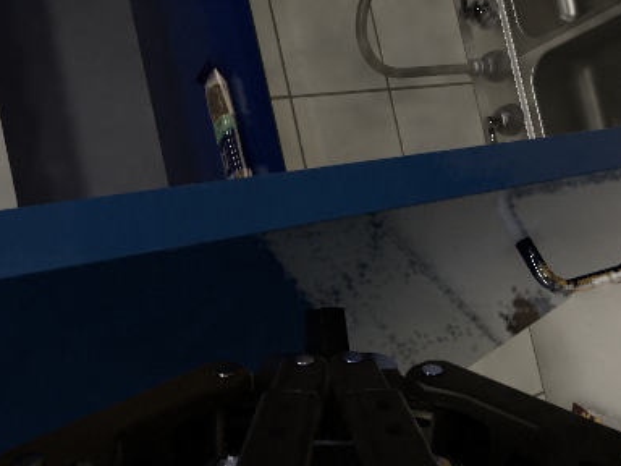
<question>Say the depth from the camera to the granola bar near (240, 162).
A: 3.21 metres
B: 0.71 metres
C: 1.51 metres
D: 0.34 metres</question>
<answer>B: 0.71 metres</answer>
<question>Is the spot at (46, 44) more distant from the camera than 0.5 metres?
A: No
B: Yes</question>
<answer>B: Yes</answer>
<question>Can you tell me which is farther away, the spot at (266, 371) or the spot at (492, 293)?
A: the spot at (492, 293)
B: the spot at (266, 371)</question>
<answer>A: the spot at (492, 293)</answer>
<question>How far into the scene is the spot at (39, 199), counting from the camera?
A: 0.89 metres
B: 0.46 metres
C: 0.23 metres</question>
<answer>A: 0.89 metres</answer>
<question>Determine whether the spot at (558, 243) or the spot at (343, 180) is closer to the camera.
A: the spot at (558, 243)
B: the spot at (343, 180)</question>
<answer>B: the spot at (343, 180)</answer>
